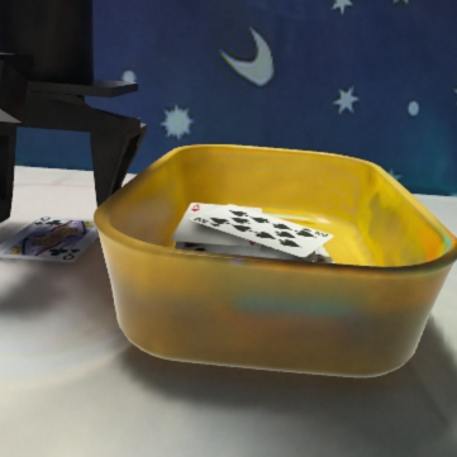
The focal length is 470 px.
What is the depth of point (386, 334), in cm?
19.0
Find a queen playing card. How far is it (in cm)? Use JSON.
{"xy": [41, 242], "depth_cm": 32.8}
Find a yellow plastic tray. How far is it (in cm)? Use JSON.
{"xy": [374, 296], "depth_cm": 17.7}
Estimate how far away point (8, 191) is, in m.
0.336
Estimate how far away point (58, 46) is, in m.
0.280
